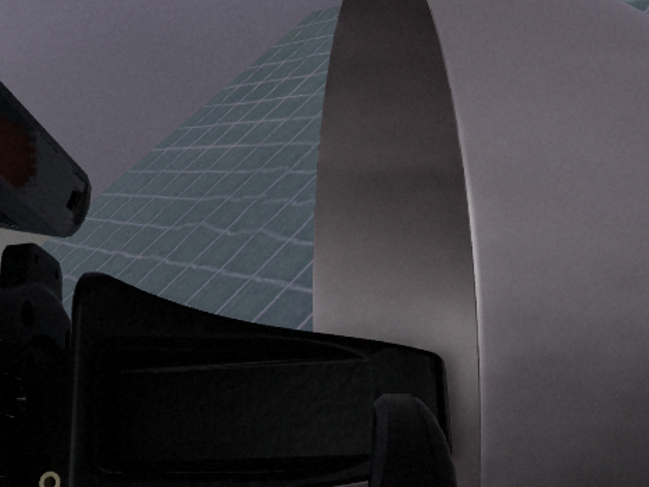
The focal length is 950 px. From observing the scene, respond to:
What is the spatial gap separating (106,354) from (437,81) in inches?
3.16

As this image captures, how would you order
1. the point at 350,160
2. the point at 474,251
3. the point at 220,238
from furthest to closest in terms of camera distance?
the point at 220,238 > the point at 350,160 > the point at 474,251

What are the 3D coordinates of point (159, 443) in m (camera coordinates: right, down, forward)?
(-0.032, 0.039, 0.186)

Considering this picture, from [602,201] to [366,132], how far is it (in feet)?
0.316

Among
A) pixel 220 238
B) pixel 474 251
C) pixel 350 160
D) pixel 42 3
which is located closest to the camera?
pixel 474 251

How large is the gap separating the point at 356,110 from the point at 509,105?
0.090 m

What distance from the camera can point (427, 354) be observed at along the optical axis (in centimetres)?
18.8

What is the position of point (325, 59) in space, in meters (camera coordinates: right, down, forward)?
(0.001, -0.190, 0.981)

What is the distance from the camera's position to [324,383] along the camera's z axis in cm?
18.7

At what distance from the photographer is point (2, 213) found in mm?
246

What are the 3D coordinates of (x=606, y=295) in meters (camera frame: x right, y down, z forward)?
(0.025, 0.005, 0.088)

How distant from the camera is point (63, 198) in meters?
0.259

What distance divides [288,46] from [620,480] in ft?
3.430

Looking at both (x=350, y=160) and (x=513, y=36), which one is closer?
(x=513, y=36)

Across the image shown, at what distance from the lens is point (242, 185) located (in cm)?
81.8

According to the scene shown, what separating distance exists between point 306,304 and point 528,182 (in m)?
0.505

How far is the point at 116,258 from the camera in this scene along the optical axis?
2.776ft

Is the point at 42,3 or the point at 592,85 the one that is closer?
the point at 592,85

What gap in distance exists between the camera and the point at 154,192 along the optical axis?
93.6 centimetres

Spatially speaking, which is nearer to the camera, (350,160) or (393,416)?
(393,416)

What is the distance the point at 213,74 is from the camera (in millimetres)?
1457

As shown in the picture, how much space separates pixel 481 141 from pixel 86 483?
110 mm

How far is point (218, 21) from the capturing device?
133.4 cm
